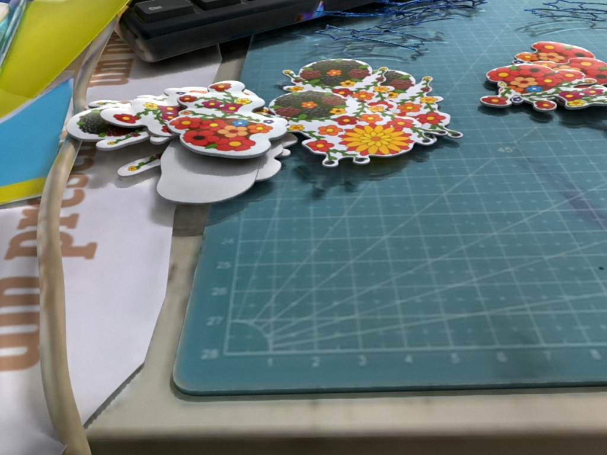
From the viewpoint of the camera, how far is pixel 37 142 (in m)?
0.203

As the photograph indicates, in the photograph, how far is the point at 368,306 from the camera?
0.141m

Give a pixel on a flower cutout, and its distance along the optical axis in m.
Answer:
[525,73], 0.237 m

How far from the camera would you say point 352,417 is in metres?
0.119

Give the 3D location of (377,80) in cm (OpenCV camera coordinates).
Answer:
(3.0, -5.9, 23.6)

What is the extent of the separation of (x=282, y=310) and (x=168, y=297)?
30mm

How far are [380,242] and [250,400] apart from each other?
0.058 meters

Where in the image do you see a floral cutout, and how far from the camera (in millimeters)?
(374, 135), 197 millimeters

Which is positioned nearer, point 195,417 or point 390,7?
point 195,417

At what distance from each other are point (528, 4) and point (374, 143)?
0.186 meters

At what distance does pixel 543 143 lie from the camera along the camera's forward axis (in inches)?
7.86

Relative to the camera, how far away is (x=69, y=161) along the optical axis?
0.180m

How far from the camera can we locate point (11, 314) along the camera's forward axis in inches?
5.55

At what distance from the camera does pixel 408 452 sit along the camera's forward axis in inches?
4.64

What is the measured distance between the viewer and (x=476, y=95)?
0.231m

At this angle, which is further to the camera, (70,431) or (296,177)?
(296,177)

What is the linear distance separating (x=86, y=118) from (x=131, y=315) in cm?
9.3

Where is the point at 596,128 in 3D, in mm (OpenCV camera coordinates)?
(103, -35, 207)

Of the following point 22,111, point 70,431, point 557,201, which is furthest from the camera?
point 22,111
